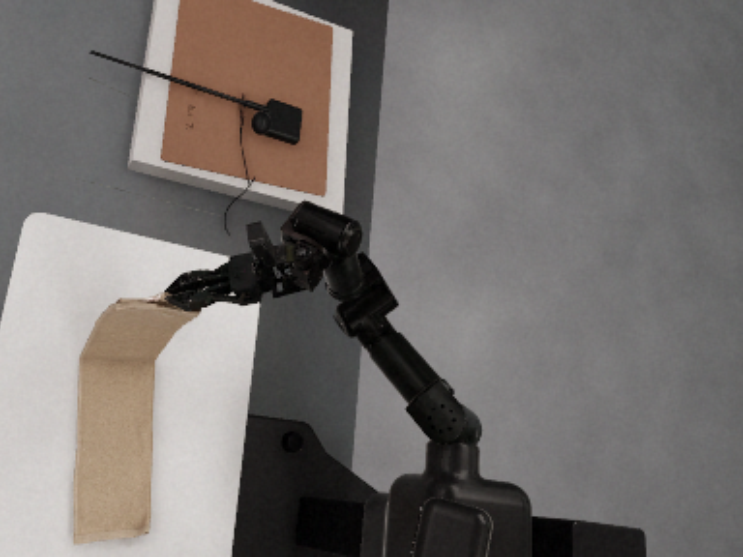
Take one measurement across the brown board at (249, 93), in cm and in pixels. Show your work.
Actual size ≈ 68.7 cm
Opposite edges: (168, 84), (330, 103)
Size in pixels = √((330 - 168)² + (103 - 84)²) = 163 px
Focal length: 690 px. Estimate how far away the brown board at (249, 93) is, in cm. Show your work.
Distance = focal length × actual size / size in pixels = 690 × 68.7 / 163 = 290.8 cm
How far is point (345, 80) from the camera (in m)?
2.956
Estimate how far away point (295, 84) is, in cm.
283.2
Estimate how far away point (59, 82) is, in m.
2.530
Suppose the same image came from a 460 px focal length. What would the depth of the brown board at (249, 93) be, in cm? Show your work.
Distance = focal length × actual size / size in pixels = 460 × 68.7 / 163 = 193.9 cm
